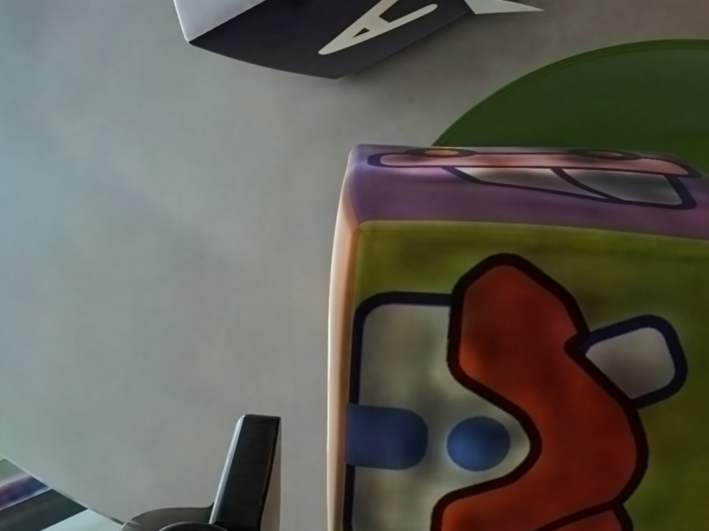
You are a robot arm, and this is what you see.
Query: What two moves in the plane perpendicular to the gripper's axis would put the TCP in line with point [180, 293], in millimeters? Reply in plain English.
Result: The sideways and vertical offset from the gripper's axis to point [180, 293] is 103 mm left and 43 mm down.
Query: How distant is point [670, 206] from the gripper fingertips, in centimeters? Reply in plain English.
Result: Point [670, 206] lies roughly 5.1 cm from the fingertips.
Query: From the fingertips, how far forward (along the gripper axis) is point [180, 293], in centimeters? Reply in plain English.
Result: The axial distance from the jaws to point [180, 293] is 22.5 cm.
